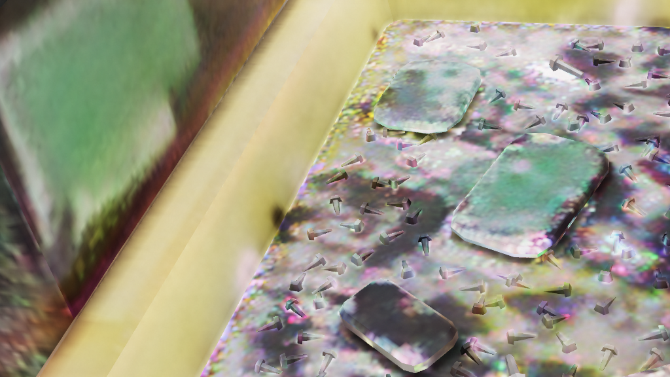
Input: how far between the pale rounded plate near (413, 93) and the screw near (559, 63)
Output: 35 mm.
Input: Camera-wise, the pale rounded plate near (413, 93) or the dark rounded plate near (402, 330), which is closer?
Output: The dark rounded plate.
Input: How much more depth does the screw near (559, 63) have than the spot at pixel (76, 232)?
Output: 62 mm.
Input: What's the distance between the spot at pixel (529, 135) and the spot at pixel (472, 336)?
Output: 56 mm.
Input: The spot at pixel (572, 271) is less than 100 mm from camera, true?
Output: No.
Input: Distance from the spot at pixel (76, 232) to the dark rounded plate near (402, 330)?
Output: 62 mm.
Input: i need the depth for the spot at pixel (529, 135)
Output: 243 mm.
